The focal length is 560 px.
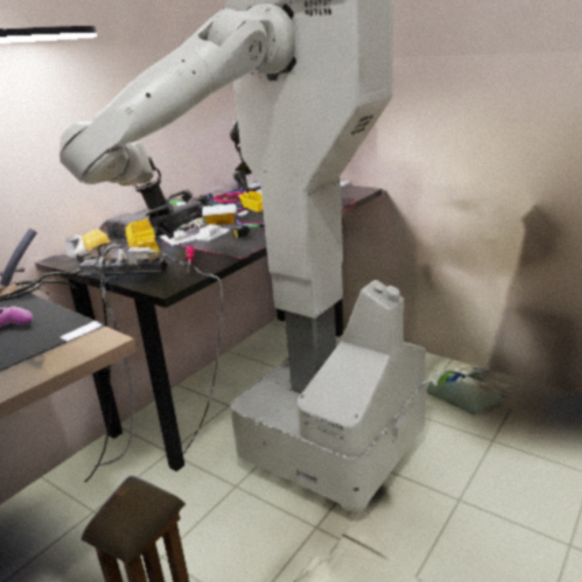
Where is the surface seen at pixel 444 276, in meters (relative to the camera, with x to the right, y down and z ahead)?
(0.637, -0.059, 2.282)

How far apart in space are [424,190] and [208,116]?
90.9 cm

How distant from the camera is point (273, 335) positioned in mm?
2725

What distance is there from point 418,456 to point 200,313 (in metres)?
1.088

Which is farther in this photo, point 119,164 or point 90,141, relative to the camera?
point 119,164

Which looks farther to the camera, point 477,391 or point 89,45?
point 477,391

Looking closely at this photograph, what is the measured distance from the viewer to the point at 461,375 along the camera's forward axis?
6.977 feet

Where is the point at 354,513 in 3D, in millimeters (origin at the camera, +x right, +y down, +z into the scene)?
(194, 672, 1689)

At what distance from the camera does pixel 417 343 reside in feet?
8.177

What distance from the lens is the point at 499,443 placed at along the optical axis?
75.27 inches

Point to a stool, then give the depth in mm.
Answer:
(135, 579), 1155 mm

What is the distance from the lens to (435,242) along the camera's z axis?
224.9 cm

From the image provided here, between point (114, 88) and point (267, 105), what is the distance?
2.296ft

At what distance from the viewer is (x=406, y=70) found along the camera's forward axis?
2052 mm

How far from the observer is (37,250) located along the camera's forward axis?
5.803ft

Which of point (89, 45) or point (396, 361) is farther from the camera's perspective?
point (89, 45)

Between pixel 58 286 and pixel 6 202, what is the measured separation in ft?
1.038

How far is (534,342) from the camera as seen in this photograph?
2155 millimetres
